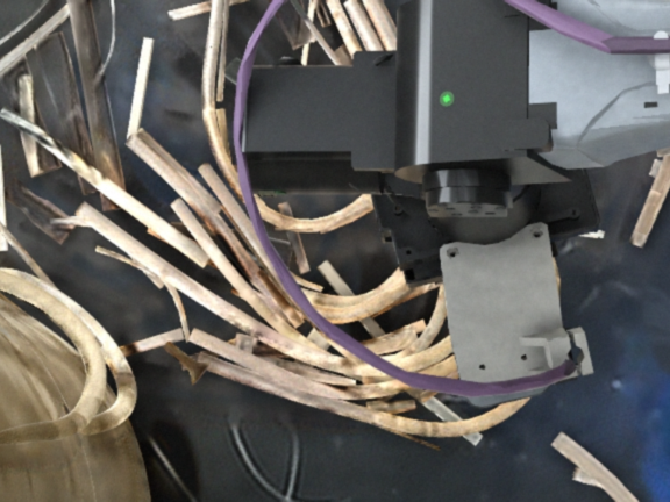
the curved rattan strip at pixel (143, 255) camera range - 1014 mm
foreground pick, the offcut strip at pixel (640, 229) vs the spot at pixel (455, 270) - the spot at pixel (455, 270)
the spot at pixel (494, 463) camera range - 1065 mm
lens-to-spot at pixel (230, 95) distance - 1106 mm
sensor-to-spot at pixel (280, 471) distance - 1074 mm
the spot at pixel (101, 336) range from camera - 1079 mm
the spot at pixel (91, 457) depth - 976 mm
